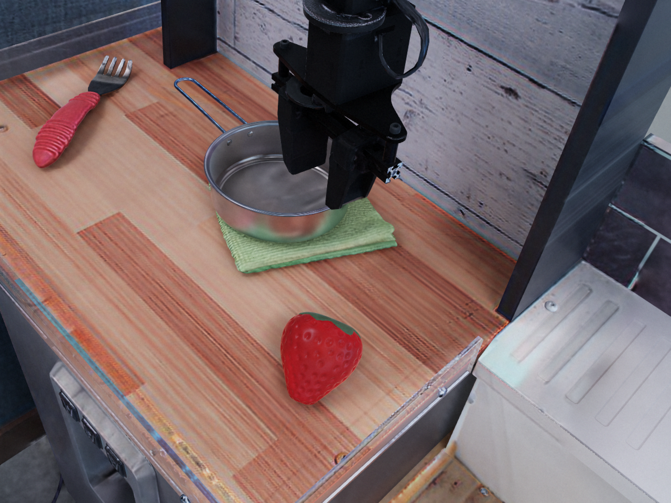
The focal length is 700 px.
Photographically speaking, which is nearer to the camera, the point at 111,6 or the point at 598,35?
the point at 598,35

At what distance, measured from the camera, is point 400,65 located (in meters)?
0.36

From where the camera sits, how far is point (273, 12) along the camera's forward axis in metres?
0.51

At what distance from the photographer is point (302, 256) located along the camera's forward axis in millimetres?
426

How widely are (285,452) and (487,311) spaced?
151 mm

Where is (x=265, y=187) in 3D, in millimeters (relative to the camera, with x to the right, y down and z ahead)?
(-46, -42, 464)

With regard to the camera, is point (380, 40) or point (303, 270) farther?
point (303, 270)

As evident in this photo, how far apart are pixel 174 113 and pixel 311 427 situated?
275 millimetres

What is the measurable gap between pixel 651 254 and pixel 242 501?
27.6cm

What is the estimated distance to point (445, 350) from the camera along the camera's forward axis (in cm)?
39.6

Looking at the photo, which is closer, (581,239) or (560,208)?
(560,208)

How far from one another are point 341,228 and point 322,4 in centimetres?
15.5

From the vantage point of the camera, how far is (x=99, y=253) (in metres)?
0.42

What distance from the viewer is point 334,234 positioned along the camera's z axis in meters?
0.44

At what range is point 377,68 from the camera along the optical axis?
1.159 feet

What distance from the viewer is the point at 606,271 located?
45.0cm

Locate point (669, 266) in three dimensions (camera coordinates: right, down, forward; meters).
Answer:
(0.197, 0.009, 0.416)
